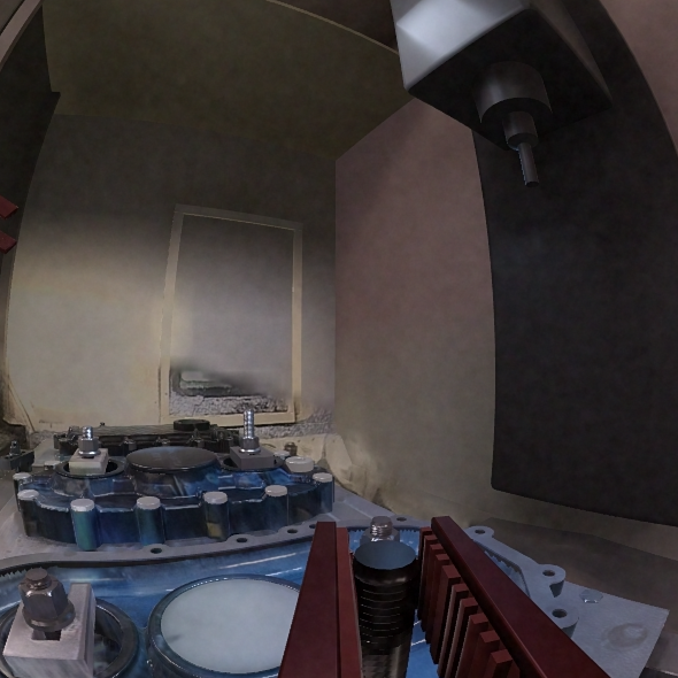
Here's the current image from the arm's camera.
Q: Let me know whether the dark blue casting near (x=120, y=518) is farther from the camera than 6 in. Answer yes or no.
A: yes
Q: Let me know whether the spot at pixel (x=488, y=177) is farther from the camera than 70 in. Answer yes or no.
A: no
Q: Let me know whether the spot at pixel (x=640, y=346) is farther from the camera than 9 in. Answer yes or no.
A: yes
